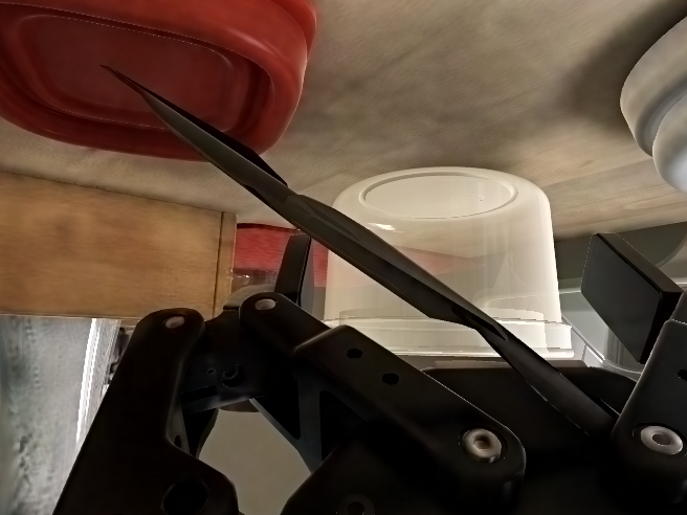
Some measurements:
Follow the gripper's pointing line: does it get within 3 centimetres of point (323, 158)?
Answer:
No.
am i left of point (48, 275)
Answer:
No.
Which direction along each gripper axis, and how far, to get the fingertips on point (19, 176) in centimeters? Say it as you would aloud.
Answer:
Left fifteen centimetres, up two centimetres, forward two centimetres.
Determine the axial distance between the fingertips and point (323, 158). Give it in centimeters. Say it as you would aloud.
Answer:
One centimetre.
